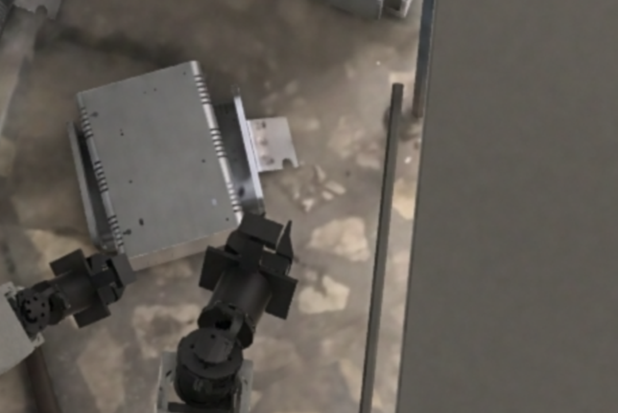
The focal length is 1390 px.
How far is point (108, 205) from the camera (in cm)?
198.2
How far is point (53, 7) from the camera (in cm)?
213.4
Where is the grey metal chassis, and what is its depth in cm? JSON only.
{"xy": [167, 123], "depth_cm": 199.8}
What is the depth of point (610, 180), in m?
1.294
